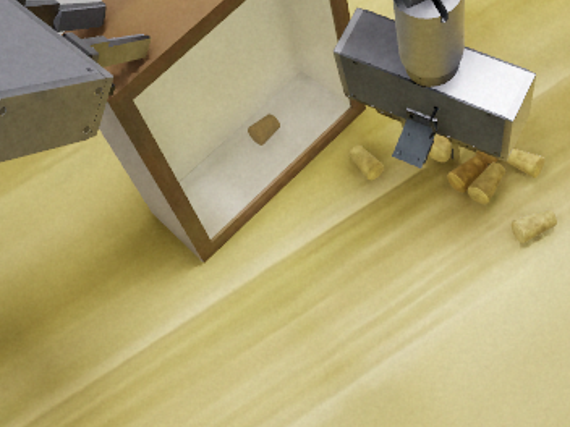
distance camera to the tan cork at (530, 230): 0.817 m
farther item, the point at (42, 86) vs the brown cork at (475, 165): the brown cork at (475, 165)
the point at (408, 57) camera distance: 0.663 m
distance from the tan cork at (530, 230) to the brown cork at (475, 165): 0.081 m
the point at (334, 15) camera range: 0.771 m
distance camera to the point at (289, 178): 0.883 m
